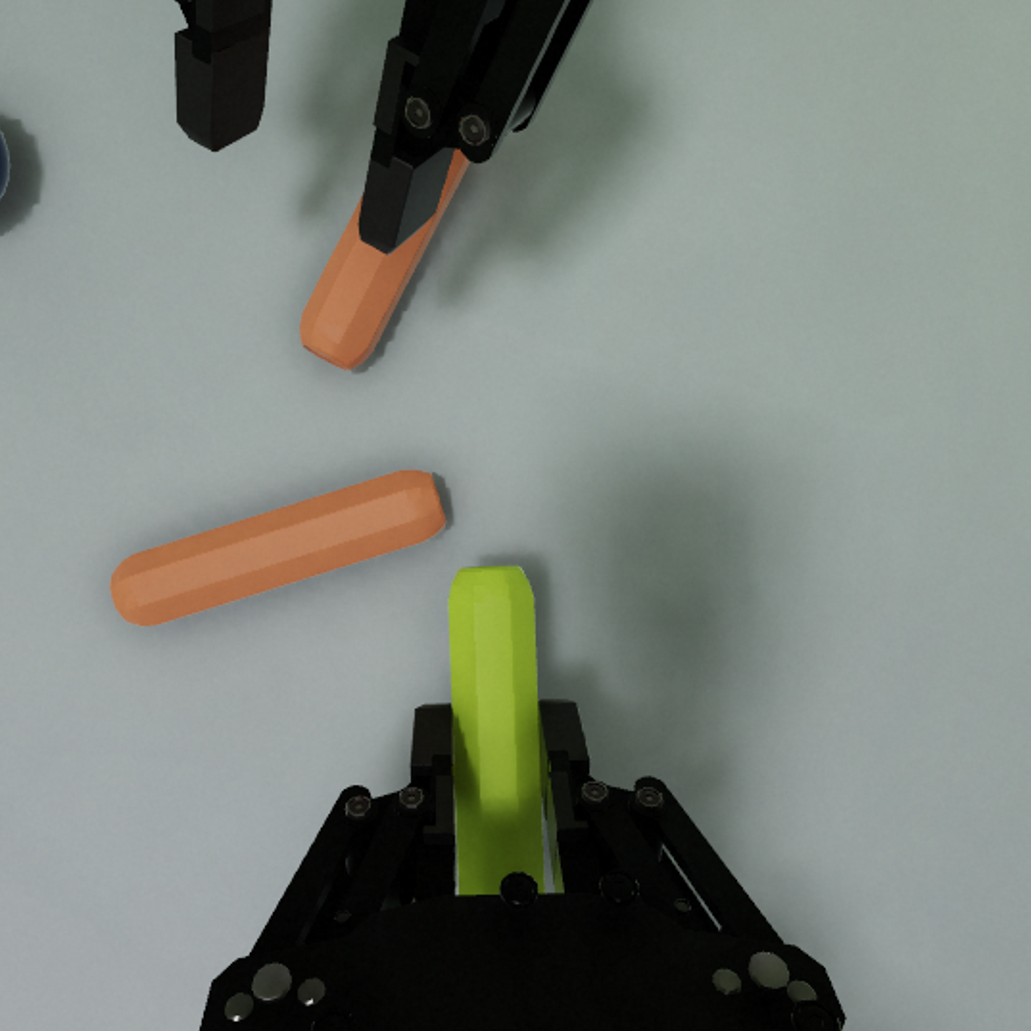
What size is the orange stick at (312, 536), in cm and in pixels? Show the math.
Physical size ≈ 8.3 cm
Opposite edges: (113, 599), (439, 497)
Size in pixels = √((439 - 113)² + (599 - 497)²) = 342 px
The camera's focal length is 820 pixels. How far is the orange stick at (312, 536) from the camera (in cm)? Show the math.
Depth = focal length × physical size / size in pixels = 820 × 8.3 / 342 = 19.9 cm
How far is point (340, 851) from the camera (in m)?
0.144
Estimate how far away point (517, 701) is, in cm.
17.2
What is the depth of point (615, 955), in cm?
12.2
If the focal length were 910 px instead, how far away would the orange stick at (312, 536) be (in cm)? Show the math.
Depth = focal length × physical size / size in pixels = 910 × 8.3 / 342 = 22.1 cm
